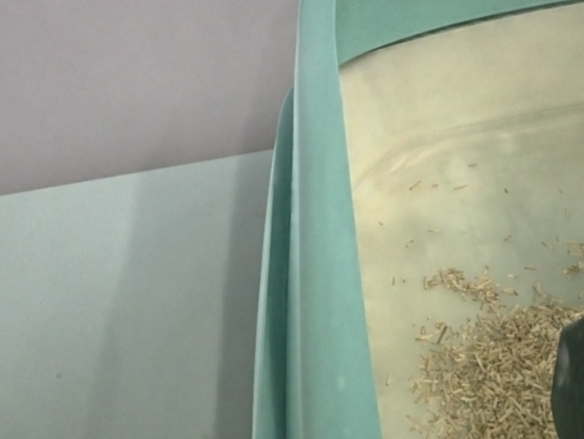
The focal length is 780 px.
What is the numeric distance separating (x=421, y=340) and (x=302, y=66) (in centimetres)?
15.5

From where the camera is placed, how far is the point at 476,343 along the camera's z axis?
379 mm

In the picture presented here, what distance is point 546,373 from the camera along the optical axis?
0.35m

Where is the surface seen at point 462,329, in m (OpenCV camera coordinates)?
(0.086, 0.056, 0.390)

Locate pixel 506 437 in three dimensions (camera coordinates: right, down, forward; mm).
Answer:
(93, 95, 335)

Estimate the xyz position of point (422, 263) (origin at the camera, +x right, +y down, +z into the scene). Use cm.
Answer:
(7.3, 2.4, 43.4)

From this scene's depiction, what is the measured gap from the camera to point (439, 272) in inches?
16.75

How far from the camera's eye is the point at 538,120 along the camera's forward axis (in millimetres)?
494

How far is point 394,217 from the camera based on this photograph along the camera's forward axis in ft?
1.54

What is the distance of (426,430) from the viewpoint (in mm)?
348

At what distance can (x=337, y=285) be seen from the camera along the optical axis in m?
0.23

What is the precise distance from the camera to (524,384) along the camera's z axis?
13.84 inches

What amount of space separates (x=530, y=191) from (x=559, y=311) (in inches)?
4.00

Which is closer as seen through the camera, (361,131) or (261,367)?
(261,367)

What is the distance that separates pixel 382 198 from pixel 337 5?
12.7cm

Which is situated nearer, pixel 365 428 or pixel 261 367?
pixel 365 428

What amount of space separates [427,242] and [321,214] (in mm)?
215

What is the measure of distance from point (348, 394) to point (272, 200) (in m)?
0.15

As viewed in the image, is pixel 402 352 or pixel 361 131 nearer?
pixel 402 352

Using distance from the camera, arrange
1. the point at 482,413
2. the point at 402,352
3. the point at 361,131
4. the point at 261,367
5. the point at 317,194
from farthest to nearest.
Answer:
the point at 361,131, the point at 402,352, the point at 482,413, the point at 261,367, the point at 317,194

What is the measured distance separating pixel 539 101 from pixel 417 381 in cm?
21.6

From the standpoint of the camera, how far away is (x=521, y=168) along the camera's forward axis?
0.48 m

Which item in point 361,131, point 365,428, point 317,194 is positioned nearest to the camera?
point 365,428
